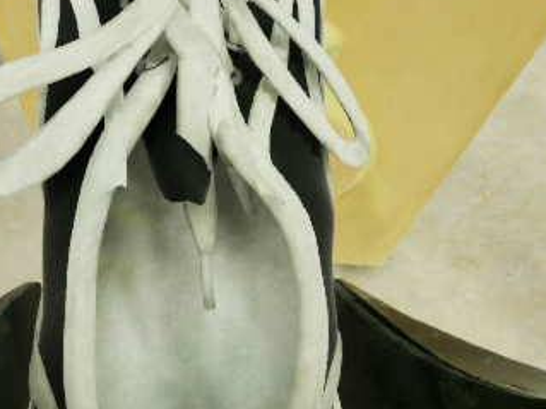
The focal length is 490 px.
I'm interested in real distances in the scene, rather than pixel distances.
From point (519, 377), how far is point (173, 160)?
0.220ft

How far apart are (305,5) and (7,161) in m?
0.10

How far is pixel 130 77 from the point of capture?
103 mm

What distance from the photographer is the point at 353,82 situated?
36.8 centimetres

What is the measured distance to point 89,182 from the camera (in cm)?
8.9

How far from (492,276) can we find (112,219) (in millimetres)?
554

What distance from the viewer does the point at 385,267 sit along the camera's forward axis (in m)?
0.59

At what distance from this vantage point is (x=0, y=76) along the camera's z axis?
0.09 meters

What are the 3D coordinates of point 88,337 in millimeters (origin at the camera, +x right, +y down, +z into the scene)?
(-31, 22, 77)

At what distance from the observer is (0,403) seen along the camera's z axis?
0.10 m

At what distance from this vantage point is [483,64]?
0.36 m

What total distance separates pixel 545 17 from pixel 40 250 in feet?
1.61

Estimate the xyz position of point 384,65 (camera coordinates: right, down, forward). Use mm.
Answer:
(68, -87, 358)

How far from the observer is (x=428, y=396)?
0.09m

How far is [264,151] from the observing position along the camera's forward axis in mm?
103

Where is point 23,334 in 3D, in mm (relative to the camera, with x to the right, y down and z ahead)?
(-65, 34, 116)

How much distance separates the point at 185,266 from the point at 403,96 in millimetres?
283

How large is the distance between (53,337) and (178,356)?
4.3cm
